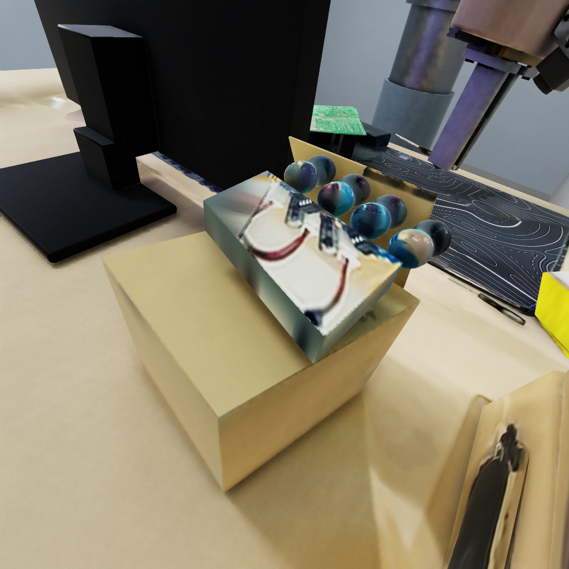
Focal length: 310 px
Operator: Which has the larger distance to the camera, pixel x=321, y=180 or pixel x=200, y=119? Answer in JSON.
Robot: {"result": "pixel x=200, y=119"}
Operator: Pixel x=492, y=250 is how far from the camera, in cm? Roughly is fine. Answer in JSON.
Robot: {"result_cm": 39}
Operator: Are the camera and the cardboard box near x=333, y=291 separated by more than 5.4 centimetres? Answer in JSON.
Robot: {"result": true}
Operator: The small screwdriver near x=512, y=316 is it farther from camera than pixel x=356, y=338? Answer in JSON.
Robot: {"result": true}
Operator: Distance from camera to pixel x=266, y=416: does it exceed 7 centimetres? Answer in JSON.
Robot: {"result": true}
Operator: I want the one farther from the camera, pixel x=223, y=83 or pixel x=429, y=115. Answer in JSON.
Robot: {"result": "pixel x=429, y=115"}
